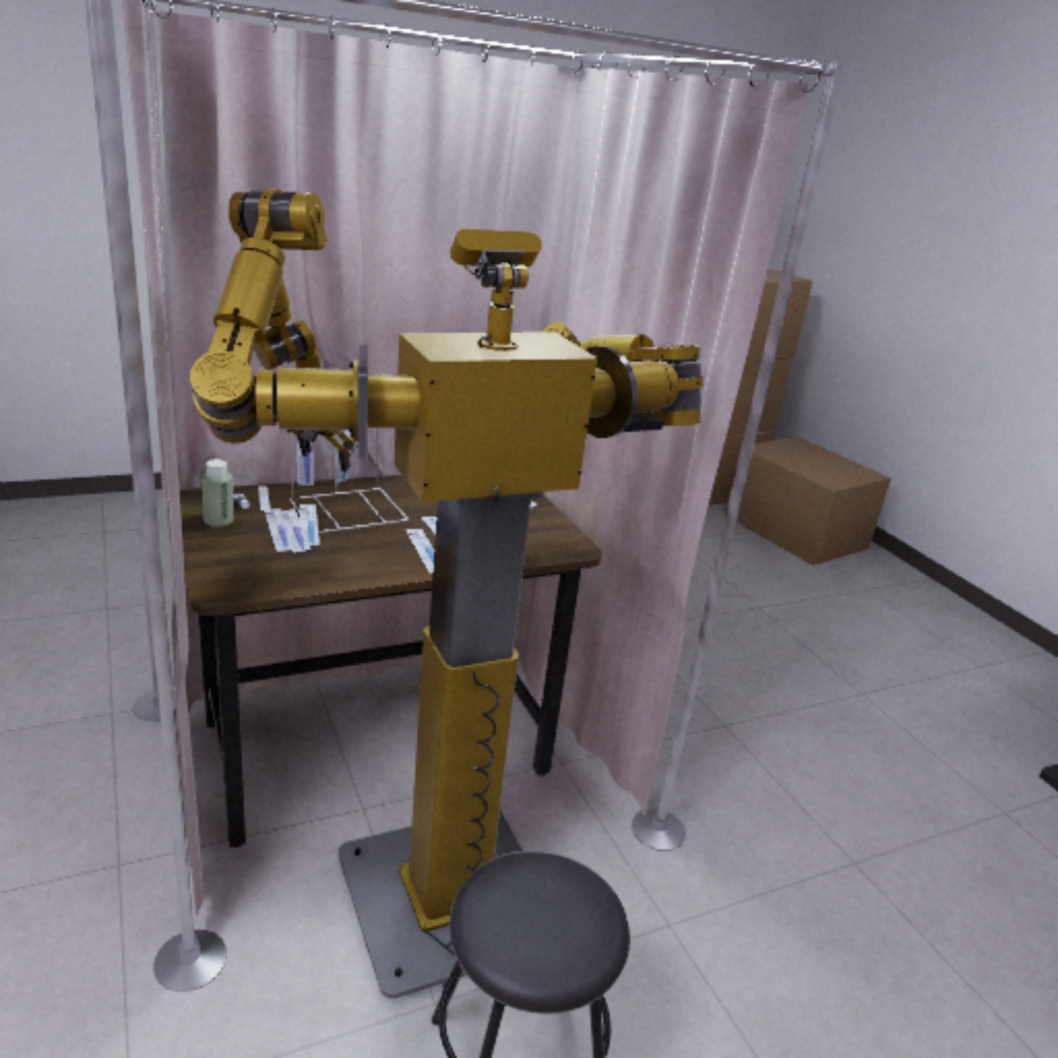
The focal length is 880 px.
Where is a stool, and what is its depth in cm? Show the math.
Location: (501, 920)
Edge pixels: (452, 946), (619, 975)
Apparent size = √((619 - 452)² + (975 - 946)²) = 169 px
Real size ≈ 28.8 cm
Depth = focal length · real size / apparent size = 880 · 28.8 / 169 = 150.0 cm
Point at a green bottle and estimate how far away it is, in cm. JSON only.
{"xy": [211, 499], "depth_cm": 211.3}
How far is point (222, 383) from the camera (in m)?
1.383
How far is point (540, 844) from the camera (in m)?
2.322
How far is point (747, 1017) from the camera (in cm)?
193.7
